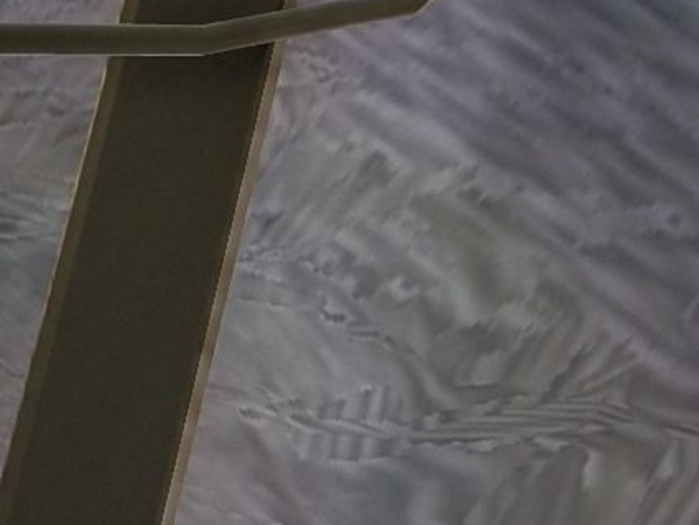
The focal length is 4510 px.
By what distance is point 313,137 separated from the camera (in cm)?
174.4

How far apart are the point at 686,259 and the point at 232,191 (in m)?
1.180

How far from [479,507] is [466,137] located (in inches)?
6.13

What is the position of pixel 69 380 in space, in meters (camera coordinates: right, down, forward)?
(-0.034, 0.014, 0.544)

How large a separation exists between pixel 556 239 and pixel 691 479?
4.36 inches

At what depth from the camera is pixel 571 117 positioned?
5.752 ft

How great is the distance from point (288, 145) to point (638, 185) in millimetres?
136

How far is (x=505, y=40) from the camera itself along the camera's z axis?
69.57 inches

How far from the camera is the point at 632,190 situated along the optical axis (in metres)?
1.740

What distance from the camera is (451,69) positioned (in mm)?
1760

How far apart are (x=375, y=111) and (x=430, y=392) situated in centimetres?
12.1

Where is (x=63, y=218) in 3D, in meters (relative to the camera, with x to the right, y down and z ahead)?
(-0.109, -0.017, 1.724)

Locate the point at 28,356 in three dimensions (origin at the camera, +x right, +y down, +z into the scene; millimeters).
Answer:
(-121, 35, 1698)

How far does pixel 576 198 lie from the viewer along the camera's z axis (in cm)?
173.8

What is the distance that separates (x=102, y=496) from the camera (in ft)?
1.762

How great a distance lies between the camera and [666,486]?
5.530 feet

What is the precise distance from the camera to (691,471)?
66.48 inches
